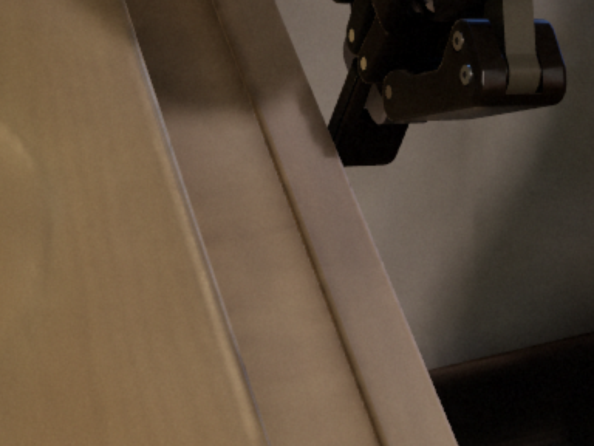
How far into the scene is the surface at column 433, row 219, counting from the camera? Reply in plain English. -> The depth at the surface at column 433, row 219 is 40.3 inches.
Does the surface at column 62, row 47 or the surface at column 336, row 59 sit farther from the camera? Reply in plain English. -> Of the surface at column 62, row 47 and the surface at column 336, row 59, the camera is farther from the surface at column 336, row 59.
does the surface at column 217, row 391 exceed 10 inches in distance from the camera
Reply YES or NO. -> YES
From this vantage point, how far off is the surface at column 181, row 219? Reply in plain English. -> The depth of the surface at column 181, row 219 is 17.3 inches.
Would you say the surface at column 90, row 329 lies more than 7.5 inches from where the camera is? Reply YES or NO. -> YES
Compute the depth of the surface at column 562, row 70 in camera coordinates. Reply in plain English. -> The z-distance from the camera to the surface at column 562, row 70 is 17.0 inches.
